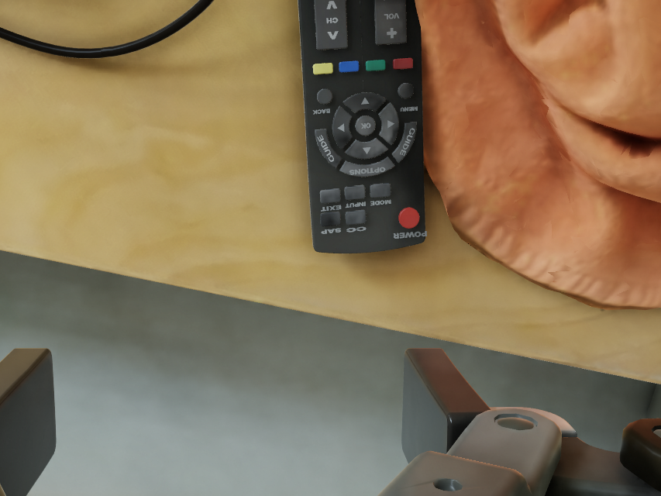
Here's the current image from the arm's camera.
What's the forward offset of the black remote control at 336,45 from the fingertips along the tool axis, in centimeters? 16.6
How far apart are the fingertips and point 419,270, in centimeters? 20.9
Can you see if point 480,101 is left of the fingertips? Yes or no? no
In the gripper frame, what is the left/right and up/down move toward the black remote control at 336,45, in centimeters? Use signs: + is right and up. [+3.5, +7.6]
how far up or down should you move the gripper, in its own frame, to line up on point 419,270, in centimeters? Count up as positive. -2.0
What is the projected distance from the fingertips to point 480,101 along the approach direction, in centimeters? 17.7
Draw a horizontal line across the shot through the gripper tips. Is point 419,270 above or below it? above
